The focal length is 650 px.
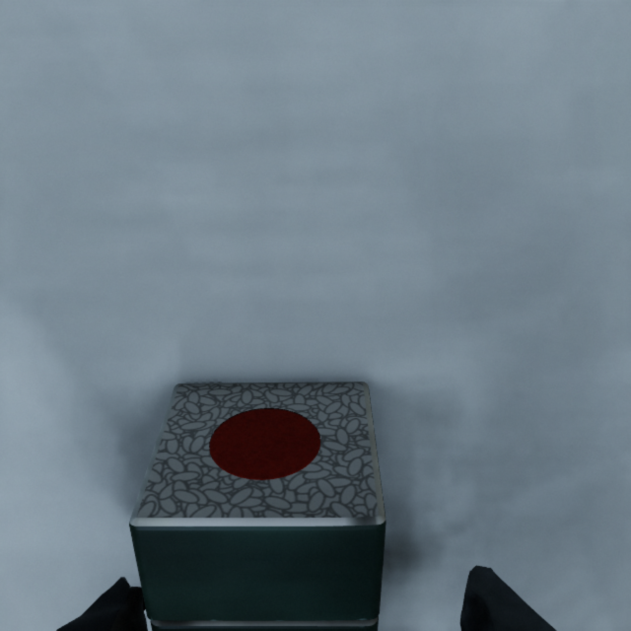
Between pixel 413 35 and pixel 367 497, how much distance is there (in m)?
0.07

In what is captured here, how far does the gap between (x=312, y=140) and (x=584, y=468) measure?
0.09 meters

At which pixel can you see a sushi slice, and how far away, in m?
[267,495], 0.097 m

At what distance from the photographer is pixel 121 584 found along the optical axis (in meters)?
0.13

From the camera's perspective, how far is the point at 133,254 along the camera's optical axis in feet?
0.37

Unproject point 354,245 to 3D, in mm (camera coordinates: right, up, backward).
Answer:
(7, 12, -111)

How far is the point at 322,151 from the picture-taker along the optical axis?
103 mm

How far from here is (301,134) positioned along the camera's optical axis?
10.2 cm

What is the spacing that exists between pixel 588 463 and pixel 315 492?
6.9cm

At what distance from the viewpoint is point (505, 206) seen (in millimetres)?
108

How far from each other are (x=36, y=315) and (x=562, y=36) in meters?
0.10

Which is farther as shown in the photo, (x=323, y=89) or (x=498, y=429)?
(x=498, y=429)

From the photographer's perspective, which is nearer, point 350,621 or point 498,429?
point 350,621

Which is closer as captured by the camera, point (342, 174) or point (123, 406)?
point (342, 174)

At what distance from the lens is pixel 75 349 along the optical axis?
4.75 inches

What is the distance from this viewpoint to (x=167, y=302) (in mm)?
116

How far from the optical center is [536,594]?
0.512 feet

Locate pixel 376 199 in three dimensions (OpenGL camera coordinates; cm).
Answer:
(1.0, 1.9, -10.7)
